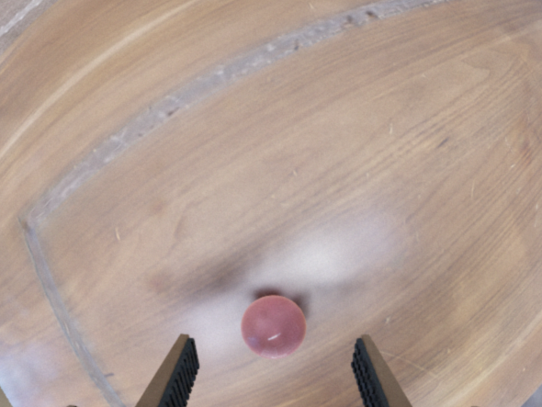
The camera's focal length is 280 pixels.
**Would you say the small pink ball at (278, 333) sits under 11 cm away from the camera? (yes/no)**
No

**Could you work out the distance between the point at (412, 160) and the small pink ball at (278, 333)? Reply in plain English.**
It comes to 15.6 cm.

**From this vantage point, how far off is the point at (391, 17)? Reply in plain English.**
About 20.2 cm.

